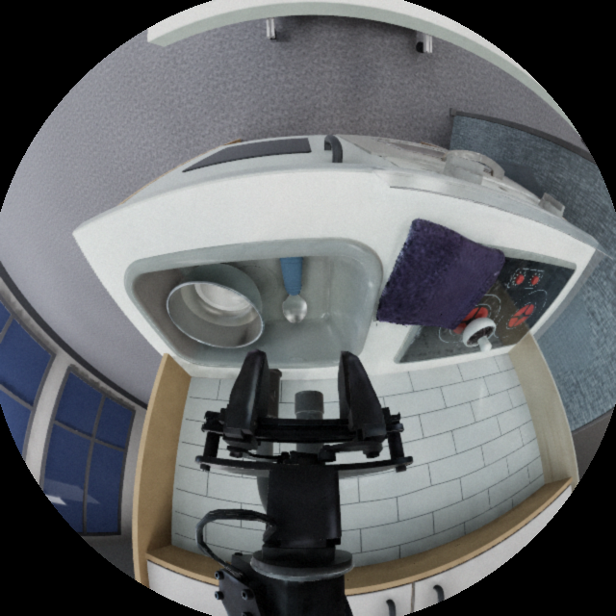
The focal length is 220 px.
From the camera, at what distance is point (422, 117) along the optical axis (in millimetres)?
471

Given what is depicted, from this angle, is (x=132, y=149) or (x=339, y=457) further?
(x=132, y=149)

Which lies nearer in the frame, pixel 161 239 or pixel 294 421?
pixel 294 421

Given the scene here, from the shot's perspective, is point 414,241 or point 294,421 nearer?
point 294,421

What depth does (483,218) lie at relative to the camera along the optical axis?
0.125m

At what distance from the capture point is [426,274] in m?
0.158

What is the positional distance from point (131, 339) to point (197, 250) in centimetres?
188.2

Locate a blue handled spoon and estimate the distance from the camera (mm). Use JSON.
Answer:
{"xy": [293, 277], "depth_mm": 234}

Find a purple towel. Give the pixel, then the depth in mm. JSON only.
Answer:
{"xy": [450, 272], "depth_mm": 153}

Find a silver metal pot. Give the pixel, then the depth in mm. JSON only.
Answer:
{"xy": [222, 298], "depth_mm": 277}

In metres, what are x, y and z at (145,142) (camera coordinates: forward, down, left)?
(0.483, -0.589, 0.578)

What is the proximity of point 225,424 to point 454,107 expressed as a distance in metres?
0.966

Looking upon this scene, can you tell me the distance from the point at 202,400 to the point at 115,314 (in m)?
1.506

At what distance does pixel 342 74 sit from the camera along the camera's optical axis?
39.0cm

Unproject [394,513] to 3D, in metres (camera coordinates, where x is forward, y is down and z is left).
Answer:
(0.179, 0.258, -0.108)

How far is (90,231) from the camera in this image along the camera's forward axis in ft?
0.390

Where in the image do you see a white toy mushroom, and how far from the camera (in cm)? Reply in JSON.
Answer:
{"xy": [479, 327], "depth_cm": 19.4}

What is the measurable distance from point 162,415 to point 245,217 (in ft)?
0.885

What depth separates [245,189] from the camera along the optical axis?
0.118 metres

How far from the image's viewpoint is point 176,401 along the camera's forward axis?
267mm

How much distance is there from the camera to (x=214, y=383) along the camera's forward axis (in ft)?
1.034
